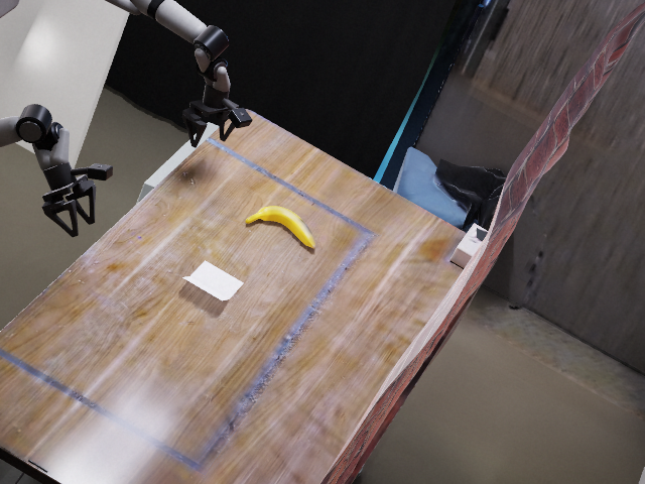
please estimate depth for the folded white paper located at (208, 280)
Use m.
4.06 m

Please report the distance between the lens and the spot at pixel (41, 132). Use m.
3.74 m

The spot at pixel (174, 243) — depth (m)?
4.13 m

Depth reading at the spot at pixel (366, 293) (m)?
4.24 m

